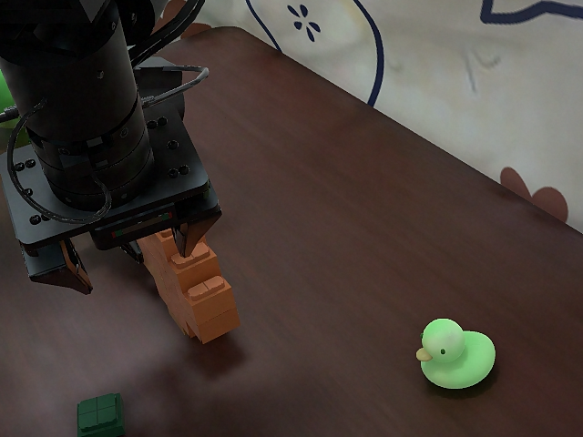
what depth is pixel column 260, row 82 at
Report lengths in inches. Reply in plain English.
38.2 inches or so.
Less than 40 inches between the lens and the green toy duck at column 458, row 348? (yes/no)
Yes.
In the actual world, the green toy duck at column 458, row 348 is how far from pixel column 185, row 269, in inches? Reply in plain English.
They're about 7.6 inches apart.
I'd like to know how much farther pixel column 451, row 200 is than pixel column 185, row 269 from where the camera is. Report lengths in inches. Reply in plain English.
6.3 inches more distance.
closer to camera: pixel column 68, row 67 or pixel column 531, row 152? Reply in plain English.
Pixel column 68, row 67 sits closer.
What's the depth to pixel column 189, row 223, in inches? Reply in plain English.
Close to 18.0 inches.
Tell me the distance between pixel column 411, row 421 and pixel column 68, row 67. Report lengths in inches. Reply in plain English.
Around 13.0 inches, point to point.
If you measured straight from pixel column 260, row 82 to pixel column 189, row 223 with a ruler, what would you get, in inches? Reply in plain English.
approx 21.2 inches
